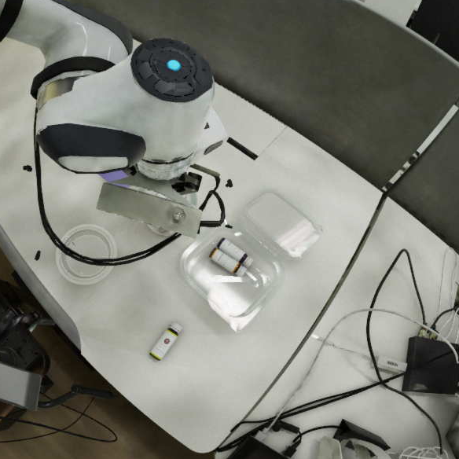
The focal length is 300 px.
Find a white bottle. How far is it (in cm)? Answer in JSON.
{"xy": [236, 265], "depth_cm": 58.2}
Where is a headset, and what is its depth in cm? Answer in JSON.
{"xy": [326, 445], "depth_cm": 38.0}
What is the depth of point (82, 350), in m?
0.483
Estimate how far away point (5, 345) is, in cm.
43.3
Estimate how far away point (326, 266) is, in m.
0.621
